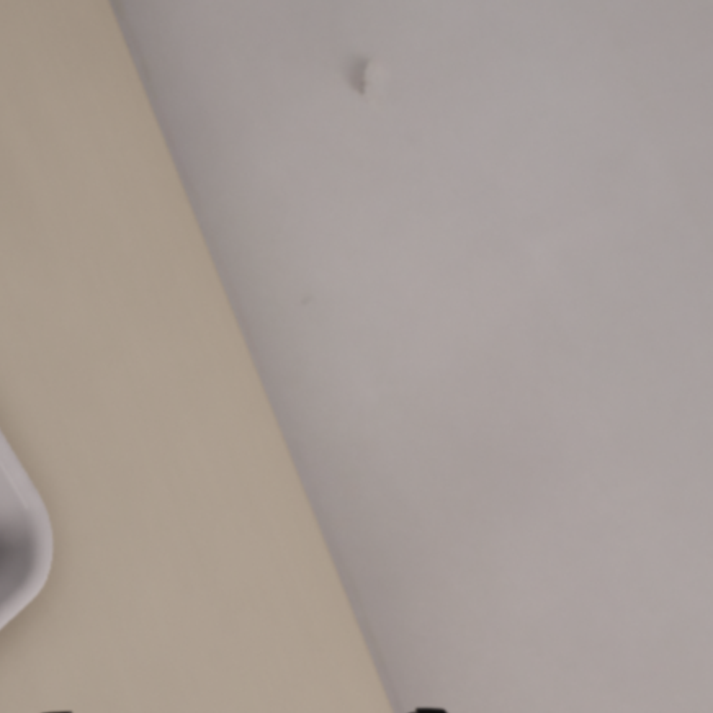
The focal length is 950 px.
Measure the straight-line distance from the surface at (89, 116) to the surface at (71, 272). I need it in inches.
Roughly 4.2 in.

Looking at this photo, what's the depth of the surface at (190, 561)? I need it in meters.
It's 0.401 m away.

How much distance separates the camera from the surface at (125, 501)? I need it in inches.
About 15.0 in.

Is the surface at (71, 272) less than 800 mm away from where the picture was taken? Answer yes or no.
Yes

